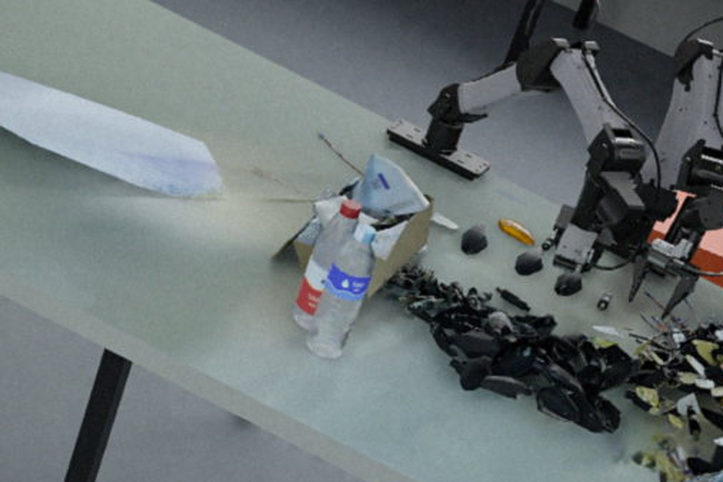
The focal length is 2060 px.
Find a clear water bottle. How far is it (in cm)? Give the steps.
Location: (337, 309)
Endpoints: (321, 292), (360, 306)
Size in pixels = √((360 − 321)² + (306 − 292)²) = 41 px
True size ≈ 6.2 cm
Distance from the camera = focal length × true size / size in pixels = 2060 × 6.2 / 41 = 311.5 cm
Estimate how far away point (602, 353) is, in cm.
339.1
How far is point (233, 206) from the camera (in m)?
3.49
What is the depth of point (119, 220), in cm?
333.7
